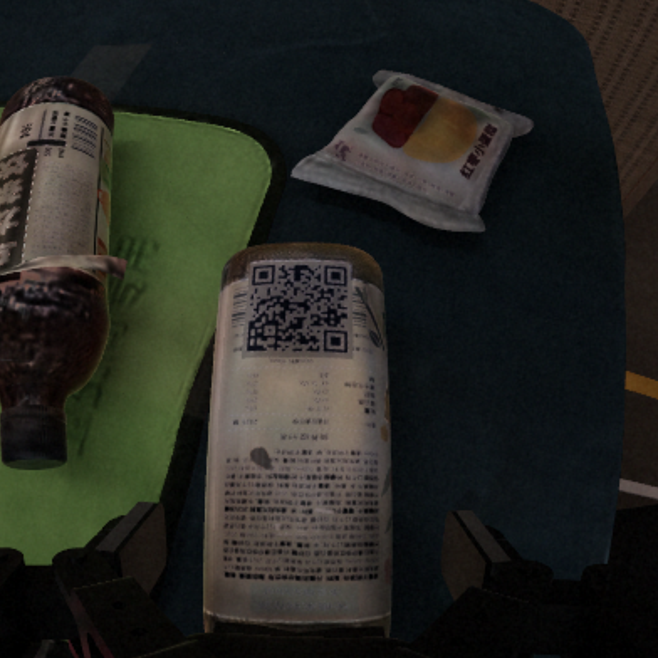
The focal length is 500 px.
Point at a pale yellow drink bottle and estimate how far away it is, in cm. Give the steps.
Location: (287, 449)
Edges: (208, 435), (390, 440)
Size in the image = sqrt((390 - 208)**2 + (440 - 435)**2) = 182 px
Real size ~ 5.8 cm
Depth = focal length * real size / size in the image = 500 * 5.8 / 182 = 15.9 cm
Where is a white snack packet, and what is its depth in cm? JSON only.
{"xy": [438, 170], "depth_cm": 22.2}
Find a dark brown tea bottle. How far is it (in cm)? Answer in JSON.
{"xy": [27, 286], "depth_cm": 16.1}
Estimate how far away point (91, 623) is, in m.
0.07
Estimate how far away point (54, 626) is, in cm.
9.2
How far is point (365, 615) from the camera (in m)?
0.13
